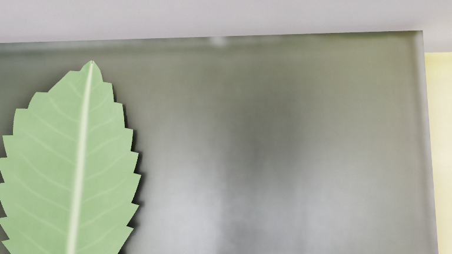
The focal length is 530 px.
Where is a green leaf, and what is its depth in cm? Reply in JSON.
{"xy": [89, 167], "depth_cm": 15.2}
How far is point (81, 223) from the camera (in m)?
0.149
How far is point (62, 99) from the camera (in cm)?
15.1
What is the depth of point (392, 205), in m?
0.148
